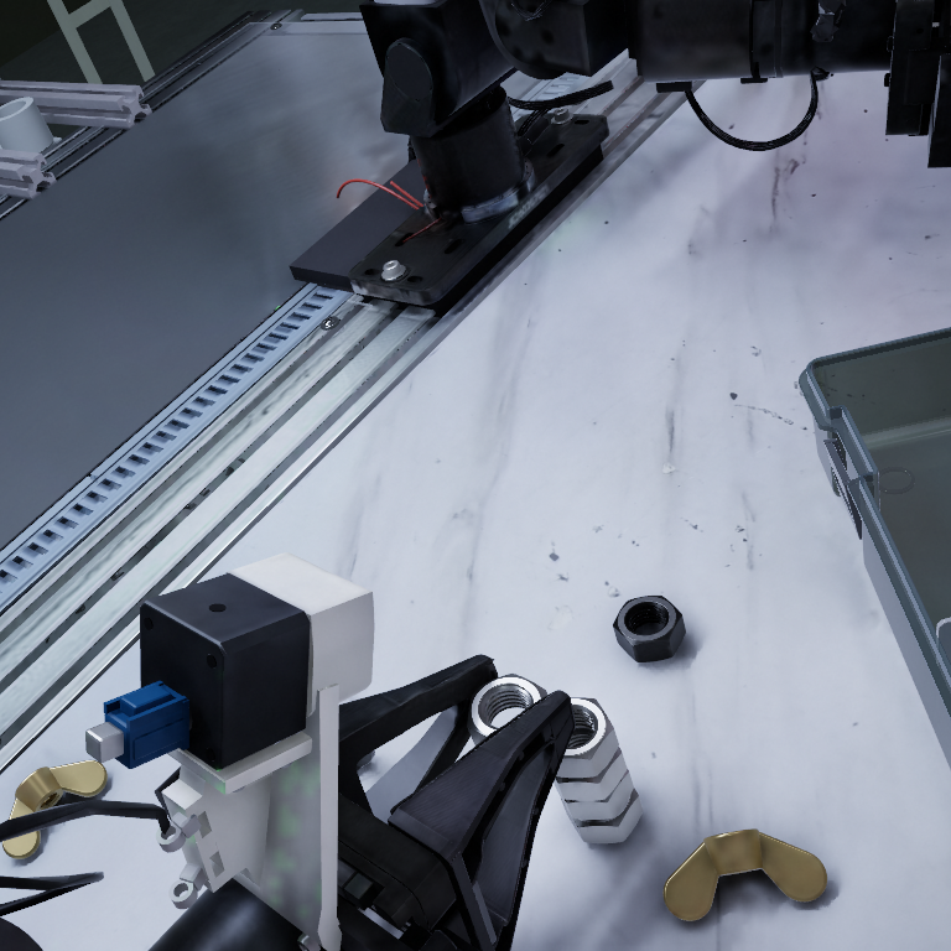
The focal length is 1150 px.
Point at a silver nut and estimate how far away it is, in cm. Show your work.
Position in the image: (577, 793)
Opposite edges: (562, 796), (626, 765)
Size in the image = √((626 − 562)² + (796 − 765)²) = 71 px
Actual size ≈ 2.3 cm
Distance = focal length × actual size / size in the image = 1150 × 2.3 / 71 = 37.3 cm
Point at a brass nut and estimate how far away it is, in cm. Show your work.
Position in the image: (65, 778)
Opposite edges: (15, 796), (106, 770)
Size in the image = √((106 − 15)² + (796 − 770)²) = 95 px
Actual size ≈ 3.7 cm
Distance = focal length × actual size / size in the image = 1150 × 3.7 / 95 = 44.8 cm
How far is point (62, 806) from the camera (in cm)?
22.0
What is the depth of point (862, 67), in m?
0.498
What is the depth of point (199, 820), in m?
0.265
